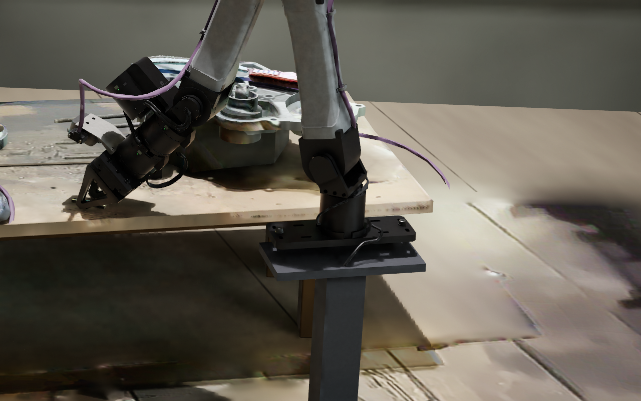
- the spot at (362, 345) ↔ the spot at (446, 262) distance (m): 0.37
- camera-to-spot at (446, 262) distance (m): 3.51
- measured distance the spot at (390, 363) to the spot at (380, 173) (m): 0.29
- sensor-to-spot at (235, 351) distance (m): 3.15
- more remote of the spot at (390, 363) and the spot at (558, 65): spot at (558, 65)
